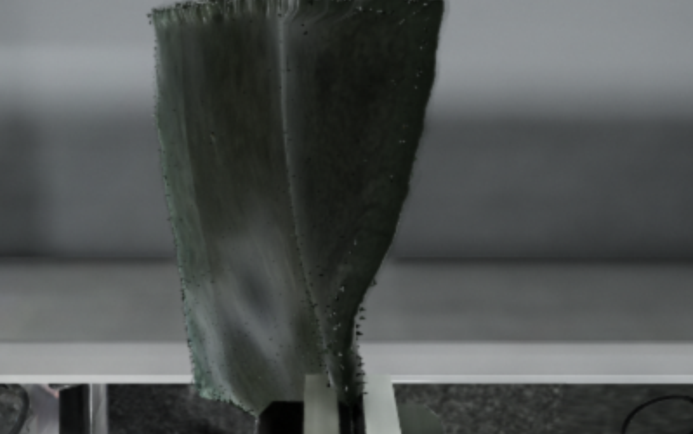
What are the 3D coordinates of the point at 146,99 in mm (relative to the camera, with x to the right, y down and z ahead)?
(-114, -66, 452)

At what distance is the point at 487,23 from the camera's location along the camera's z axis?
0.447 metres

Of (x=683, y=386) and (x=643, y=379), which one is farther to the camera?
(x=683, y=386)

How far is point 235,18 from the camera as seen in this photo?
179mm

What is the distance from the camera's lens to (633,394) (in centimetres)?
130.6

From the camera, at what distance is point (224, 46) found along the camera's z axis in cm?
18.5

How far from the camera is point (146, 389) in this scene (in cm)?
127.7

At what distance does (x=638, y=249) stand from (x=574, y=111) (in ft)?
0.313

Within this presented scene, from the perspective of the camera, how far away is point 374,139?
0.357 ft

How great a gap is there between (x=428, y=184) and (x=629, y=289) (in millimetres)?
127

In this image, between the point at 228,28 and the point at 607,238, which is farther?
the point at 607,238

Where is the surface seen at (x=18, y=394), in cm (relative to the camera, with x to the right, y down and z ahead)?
(-31.7, 17.2, 74.5)

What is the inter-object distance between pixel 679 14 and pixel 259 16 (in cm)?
35.4

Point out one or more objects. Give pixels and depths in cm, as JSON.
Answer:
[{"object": "dark cloth", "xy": [275, 106], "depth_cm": 16.8}]

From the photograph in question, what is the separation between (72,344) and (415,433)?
0.287 metres

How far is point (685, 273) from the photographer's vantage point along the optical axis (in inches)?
18.28

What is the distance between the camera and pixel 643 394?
1.307 meters

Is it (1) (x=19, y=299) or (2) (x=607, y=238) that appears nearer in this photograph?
(1) (x=19, y=299)
